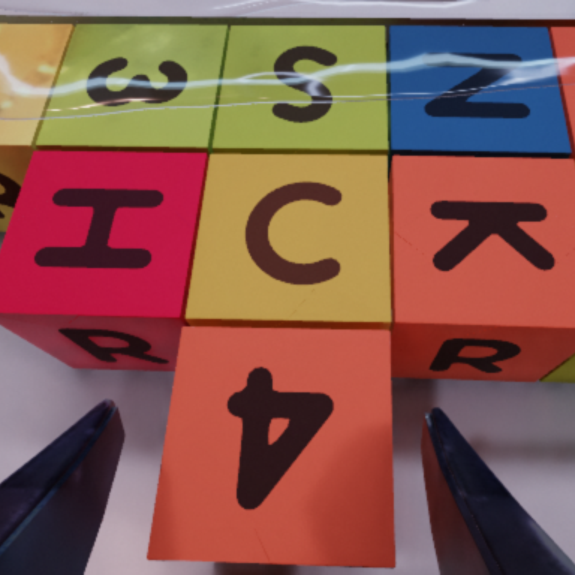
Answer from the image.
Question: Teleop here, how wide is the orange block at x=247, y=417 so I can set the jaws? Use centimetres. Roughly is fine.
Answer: My estimate is 5 cm.

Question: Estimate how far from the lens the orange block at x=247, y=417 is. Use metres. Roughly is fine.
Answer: The depth is 0.11 m.

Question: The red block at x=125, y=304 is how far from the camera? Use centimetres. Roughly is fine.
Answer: Around 13 cm.

